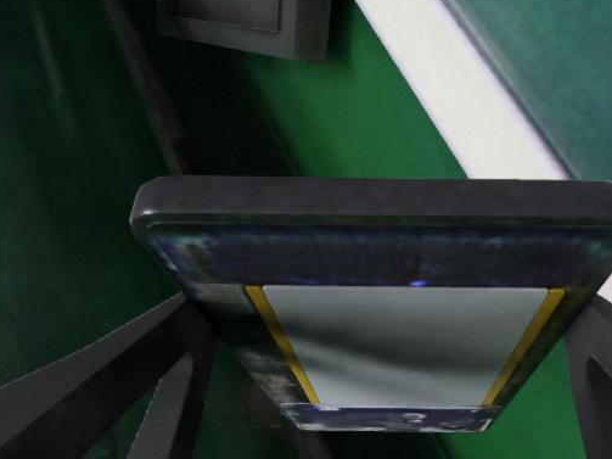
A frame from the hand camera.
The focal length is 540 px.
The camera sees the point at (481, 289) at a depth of 4 inches.
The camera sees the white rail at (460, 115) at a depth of 11 inches.
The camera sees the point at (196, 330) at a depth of 4 inches.
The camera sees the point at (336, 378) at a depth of 6 inches.
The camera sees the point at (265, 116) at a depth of 19 inches.
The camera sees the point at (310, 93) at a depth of 17 inches.
